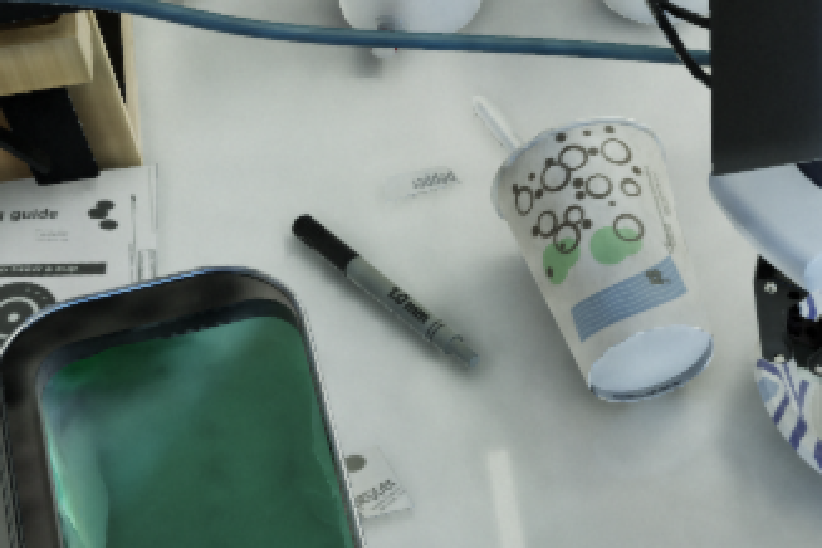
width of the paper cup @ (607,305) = 7.2 cm.
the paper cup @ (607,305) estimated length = 13.5 cm.
